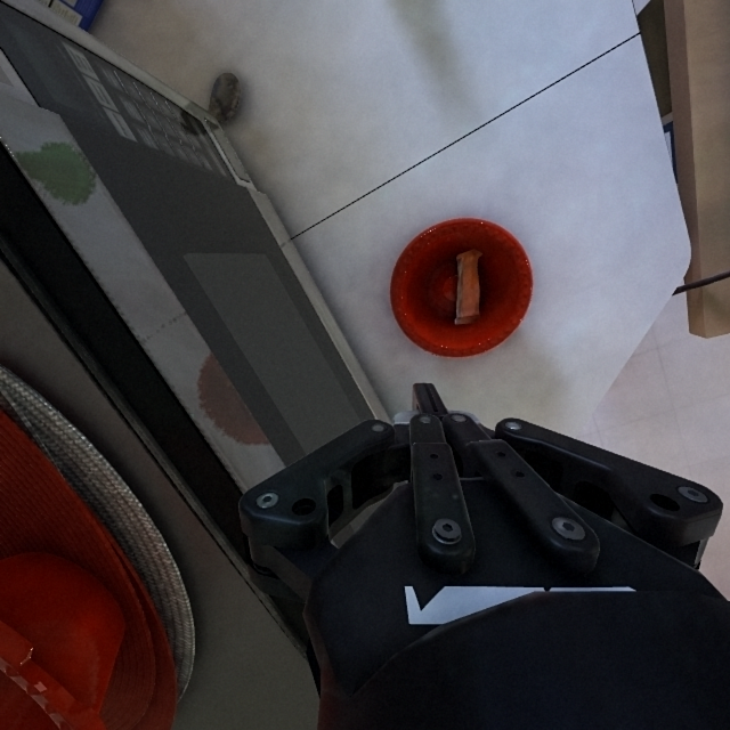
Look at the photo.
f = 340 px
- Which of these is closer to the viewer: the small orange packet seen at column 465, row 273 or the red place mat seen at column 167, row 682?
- The red place mat.
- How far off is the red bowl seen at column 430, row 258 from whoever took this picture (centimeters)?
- About 38.6 centimeters.
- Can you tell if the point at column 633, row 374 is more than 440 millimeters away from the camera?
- Yes.
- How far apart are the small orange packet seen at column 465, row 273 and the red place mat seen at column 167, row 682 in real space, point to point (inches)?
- About 16.9 inches.
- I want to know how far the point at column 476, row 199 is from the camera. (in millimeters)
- About 376 millimeters.
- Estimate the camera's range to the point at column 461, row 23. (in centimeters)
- About 33.0 centimeters.
